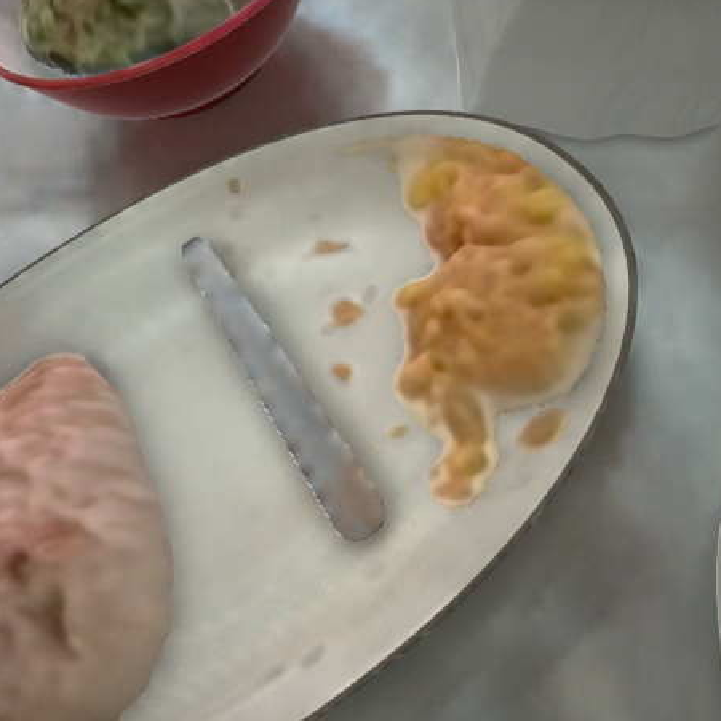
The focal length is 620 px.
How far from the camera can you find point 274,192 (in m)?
0.247

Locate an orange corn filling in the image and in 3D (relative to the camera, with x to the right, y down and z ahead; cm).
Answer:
[512, 259], at (4.9, -3.3, 20.0)

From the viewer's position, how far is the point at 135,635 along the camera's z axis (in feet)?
0.582

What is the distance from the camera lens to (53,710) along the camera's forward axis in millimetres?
167

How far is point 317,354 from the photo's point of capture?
0.220m

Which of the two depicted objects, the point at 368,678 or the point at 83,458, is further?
the point at 83,458

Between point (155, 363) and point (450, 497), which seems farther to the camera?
point (155, 363)

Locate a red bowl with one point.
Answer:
(192, 71)

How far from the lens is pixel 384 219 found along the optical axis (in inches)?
9.31

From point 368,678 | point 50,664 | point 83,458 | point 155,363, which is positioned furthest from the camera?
point 155,363

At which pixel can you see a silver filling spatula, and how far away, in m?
(278, 395), 0.206 m

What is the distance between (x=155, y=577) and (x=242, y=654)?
3.7 centimetres

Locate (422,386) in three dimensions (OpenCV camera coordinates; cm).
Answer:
(2.0, 0.8, 20.1)

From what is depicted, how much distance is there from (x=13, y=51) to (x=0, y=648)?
0.276m

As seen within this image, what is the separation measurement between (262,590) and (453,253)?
5.06 inches

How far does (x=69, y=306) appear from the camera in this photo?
9.65 inches

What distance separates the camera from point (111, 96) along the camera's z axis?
0.264 m

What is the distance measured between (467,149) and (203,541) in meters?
0.162

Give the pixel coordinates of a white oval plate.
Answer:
[243,659]

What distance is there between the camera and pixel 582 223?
7.66 inches

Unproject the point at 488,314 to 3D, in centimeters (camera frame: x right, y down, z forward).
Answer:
(4.1, -1.5, 19.7)
